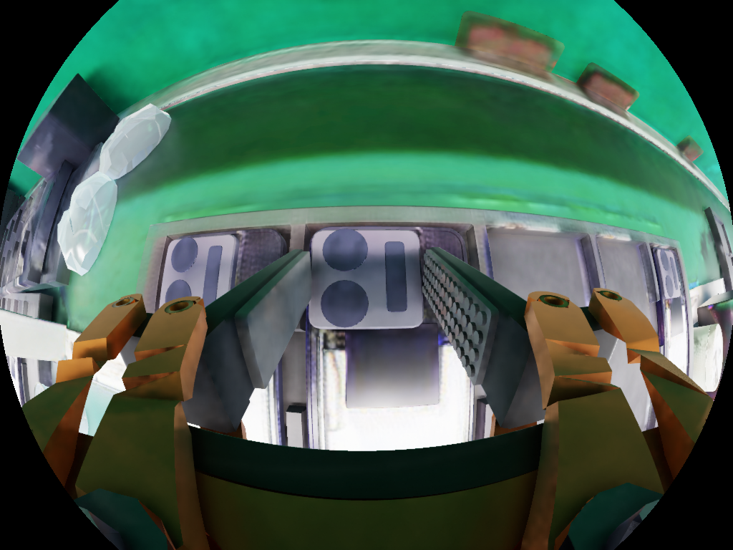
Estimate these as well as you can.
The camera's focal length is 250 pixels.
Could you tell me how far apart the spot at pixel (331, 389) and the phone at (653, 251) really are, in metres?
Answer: About 0.282 metres
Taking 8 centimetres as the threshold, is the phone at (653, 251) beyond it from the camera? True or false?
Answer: True
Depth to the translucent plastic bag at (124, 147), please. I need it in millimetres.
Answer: About 156 millimetres
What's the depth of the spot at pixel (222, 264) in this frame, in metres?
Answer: About 0.114 metres
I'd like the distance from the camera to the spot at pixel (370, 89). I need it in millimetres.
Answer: About 189 millimetres
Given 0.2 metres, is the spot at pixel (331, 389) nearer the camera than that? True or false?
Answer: True
